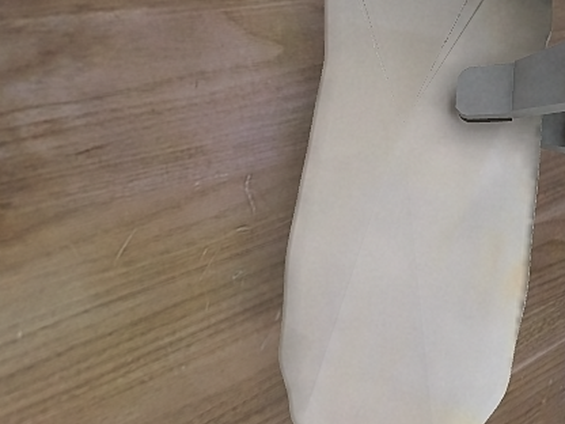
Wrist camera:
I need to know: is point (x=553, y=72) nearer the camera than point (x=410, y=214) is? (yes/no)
yes
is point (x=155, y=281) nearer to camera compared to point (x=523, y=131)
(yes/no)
no
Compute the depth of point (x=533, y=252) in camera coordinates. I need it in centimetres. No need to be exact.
about 42cm
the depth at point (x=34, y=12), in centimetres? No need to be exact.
about 21cm
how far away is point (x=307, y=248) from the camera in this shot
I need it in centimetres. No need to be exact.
about 21cm
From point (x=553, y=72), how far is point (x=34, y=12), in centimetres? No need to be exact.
about 20cm
